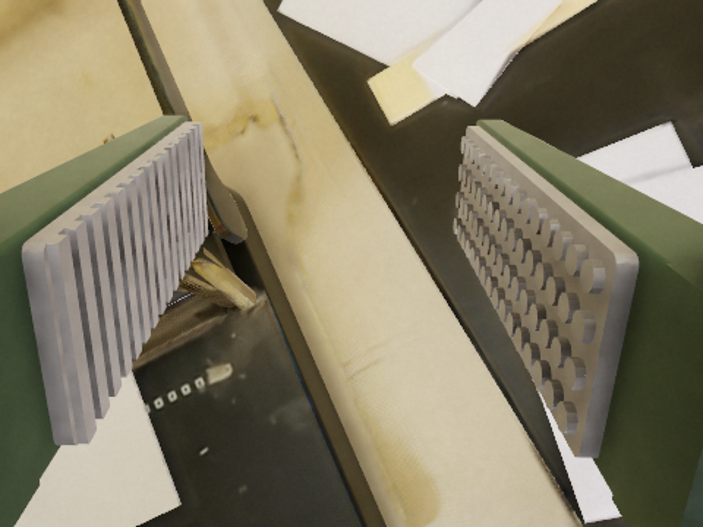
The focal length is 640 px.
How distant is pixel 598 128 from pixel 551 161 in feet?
0.877

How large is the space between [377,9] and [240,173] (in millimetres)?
121

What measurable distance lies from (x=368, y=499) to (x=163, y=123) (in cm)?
25.6

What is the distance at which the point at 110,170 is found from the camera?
77mm

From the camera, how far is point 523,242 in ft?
0.260

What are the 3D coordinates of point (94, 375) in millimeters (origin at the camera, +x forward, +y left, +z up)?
(65, 27, -12)

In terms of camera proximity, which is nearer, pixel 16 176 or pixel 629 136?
pixel 629 136

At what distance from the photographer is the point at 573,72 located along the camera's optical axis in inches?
13.19

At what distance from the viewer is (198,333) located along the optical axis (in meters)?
0.331

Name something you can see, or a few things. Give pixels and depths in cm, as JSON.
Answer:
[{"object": "yellow paper strip", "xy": [396, 82], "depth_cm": 35.5}, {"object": "white paper strip", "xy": [484, 41], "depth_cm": 34.2}]

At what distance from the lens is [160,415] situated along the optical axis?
1.081 ft

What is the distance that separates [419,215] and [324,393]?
10.7cm

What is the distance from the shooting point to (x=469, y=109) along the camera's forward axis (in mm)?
345

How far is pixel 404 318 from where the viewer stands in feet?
1.102

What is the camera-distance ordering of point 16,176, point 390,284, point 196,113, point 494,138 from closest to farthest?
1. point 494,138
2. point 390,284
3. point 196,113
4. point 16,176

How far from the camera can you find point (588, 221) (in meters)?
0.065

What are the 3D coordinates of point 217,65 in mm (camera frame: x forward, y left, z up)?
(383, 82, 121)

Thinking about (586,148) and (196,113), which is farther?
(196,113)
